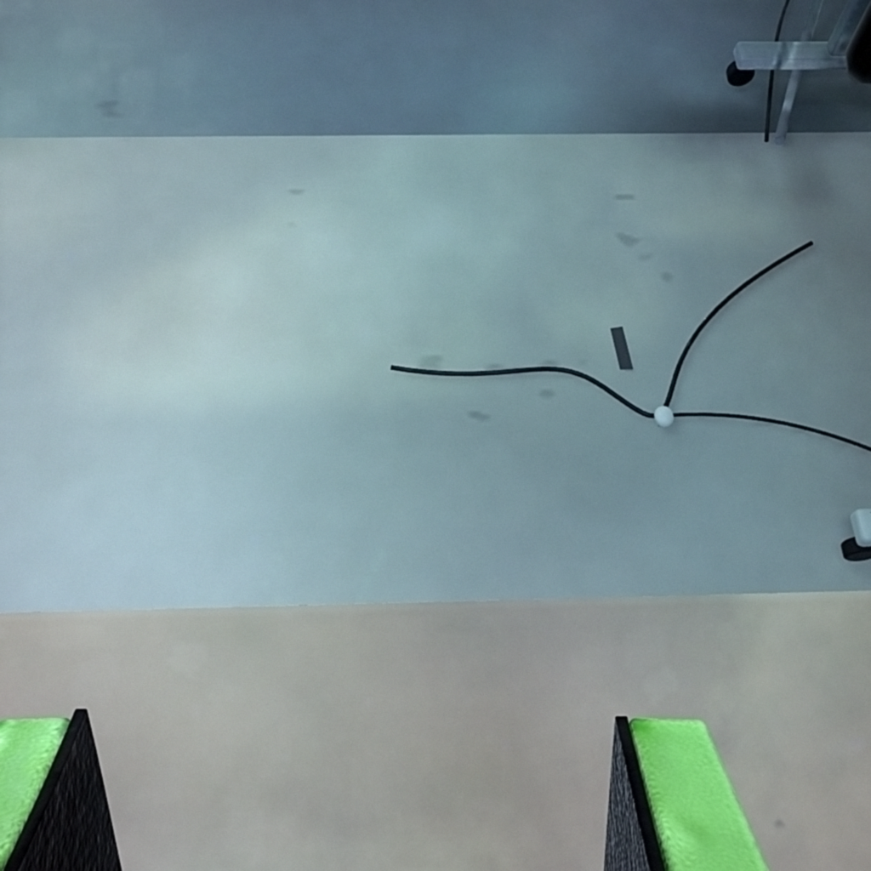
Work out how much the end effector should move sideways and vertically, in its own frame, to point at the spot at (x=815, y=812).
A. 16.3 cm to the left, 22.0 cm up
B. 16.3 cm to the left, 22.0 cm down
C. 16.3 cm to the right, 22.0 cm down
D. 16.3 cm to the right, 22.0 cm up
C
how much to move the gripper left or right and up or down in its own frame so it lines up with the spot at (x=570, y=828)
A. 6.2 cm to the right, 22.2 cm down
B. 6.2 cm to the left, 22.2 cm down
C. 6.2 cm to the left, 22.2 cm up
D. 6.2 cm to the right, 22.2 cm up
A
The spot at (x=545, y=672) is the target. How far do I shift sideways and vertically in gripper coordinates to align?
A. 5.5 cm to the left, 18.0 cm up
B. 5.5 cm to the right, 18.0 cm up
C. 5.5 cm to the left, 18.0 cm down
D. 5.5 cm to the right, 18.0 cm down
D
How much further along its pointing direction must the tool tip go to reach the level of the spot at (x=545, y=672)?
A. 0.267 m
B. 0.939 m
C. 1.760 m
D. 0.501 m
A
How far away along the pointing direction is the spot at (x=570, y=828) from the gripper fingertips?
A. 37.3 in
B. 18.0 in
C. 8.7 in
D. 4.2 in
C
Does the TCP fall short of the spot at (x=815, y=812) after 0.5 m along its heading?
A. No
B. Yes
A
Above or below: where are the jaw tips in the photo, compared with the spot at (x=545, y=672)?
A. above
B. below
B
